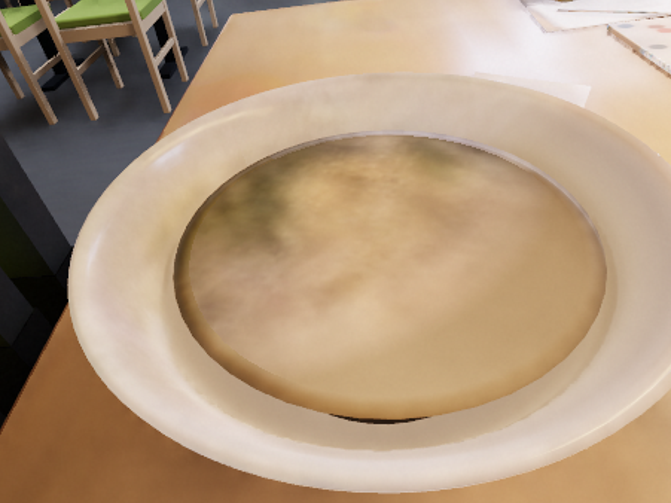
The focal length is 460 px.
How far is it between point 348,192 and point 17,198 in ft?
1.317

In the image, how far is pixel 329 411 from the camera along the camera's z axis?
119 mm

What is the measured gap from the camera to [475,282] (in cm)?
14.8

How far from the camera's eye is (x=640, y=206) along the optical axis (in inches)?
5.96

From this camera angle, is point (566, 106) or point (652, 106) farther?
point (652, 106)

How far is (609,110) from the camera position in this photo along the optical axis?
37.5 cm

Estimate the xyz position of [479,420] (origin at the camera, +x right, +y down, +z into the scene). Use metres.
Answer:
(0.043, 0.051, 0.141)

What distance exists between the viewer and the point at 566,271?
0.487ft

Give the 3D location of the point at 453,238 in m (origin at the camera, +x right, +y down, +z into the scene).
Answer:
(0.041, -0.004, 0.164)

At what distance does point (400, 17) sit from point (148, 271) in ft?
1.835

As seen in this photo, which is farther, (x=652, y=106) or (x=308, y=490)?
(x=652, y=106)

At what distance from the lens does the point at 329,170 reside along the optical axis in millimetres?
203

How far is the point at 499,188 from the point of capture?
0.184 m

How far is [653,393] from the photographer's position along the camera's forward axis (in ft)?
0.312

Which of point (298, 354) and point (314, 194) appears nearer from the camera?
point (298, 354)

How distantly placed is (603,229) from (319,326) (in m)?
0.105

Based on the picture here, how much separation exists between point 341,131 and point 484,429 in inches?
6.13
